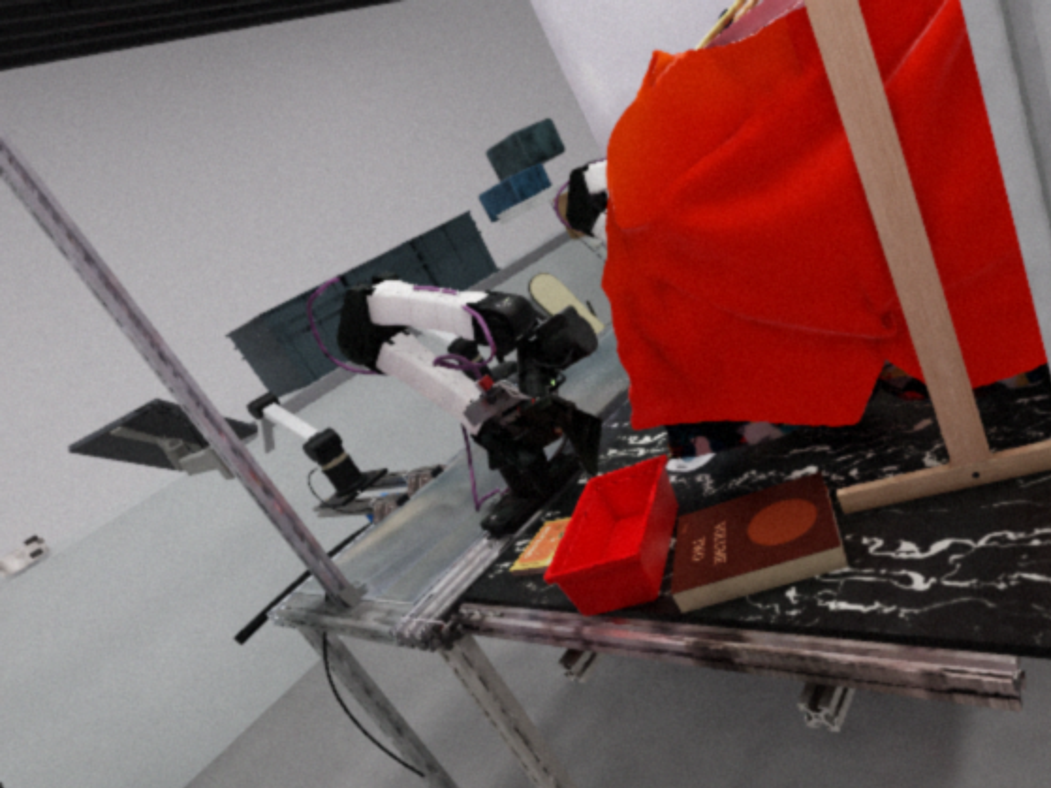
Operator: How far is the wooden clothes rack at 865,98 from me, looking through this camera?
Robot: About 508 millimetres from the camera.
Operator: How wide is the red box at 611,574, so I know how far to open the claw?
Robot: It measures about 127 millimetres.
